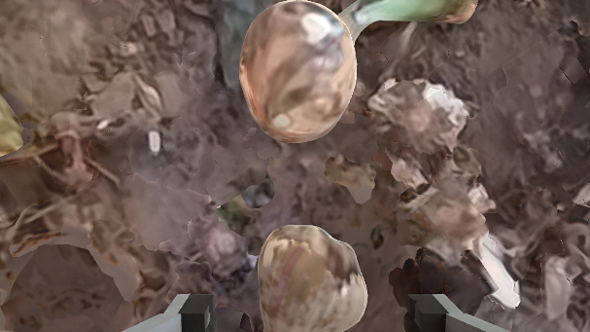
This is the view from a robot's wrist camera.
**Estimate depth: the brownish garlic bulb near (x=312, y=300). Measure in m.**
It's 0.13 m away.

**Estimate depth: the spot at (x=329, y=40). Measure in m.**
It's 0.12 m away.

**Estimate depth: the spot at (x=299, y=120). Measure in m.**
It's 0.12 m away.

